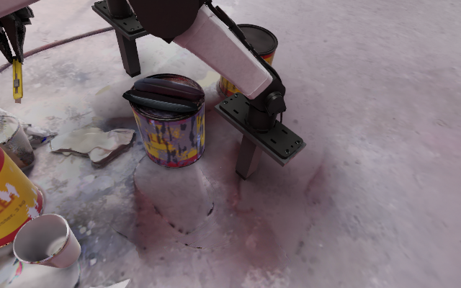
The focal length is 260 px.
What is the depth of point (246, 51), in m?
0.38
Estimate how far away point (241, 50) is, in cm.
36.5
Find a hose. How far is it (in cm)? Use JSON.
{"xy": [29, 53], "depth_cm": 93.2}
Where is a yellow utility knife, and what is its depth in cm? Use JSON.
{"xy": [17, 95], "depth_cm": 45.3}
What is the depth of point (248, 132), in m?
0.57
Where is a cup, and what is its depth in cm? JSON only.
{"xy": [44, 243], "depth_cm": 53.5}
